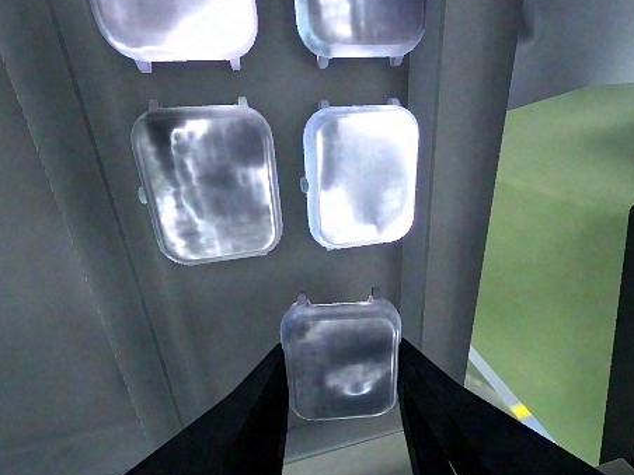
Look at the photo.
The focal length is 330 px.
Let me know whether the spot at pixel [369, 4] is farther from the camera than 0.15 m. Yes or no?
no
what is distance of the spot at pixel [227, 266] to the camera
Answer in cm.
around 11.7 cm
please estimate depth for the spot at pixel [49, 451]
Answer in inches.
around 5.0 in
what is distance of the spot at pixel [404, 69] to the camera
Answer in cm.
around 10.5 cm
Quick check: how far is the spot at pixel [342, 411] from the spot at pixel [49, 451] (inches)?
around 4.3 in
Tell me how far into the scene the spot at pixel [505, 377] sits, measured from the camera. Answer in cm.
around 50.8 cm
